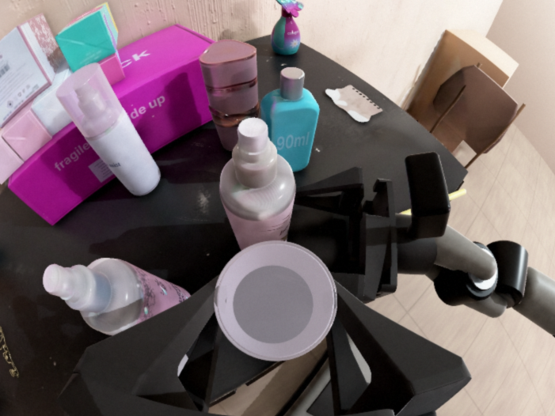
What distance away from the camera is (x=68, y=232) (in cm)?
25.9

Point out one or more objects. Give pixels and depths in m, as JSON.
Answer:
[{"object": "white spray bottle", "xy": [110, 148], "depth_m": 0.200}, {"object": "pink spray bottle", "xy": [270, 198], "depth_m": 0.142}, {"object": "torn note paper", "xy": [350, 102], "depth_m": 0.376}]

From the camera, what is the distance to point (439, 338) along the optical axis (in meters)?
0.89

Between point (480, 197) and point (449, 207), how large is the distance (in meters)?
1.76

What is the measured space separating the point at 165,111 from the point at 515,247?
444 mm

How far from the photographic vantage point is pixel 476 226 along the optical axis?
3.831 feet

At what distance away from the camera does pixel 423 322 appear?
0.94 metres

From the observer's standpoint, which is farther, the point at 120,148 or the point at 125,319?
the point at 120,148

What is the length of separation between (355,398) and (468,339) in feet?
4.64

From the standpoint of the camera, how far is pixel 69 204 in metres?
0.26

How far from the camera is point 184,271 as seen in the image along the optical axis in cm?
24.8

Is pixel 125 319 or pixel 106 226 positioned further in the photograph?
pixel 106 226

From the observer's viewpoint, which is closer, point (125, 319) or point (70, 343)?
point (125, 319)

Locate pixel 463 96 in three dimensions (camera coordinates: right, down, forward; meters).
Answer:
(1.126, -0.680, 1.057)

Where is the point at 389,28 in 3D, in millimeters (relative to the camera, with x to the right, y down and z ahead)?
(456, -725, 721)

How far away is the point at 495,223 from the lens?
118.1cm

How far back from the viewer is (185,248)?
26.0 centimetres

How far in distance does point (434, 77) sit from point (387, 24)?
81.5 centimetres
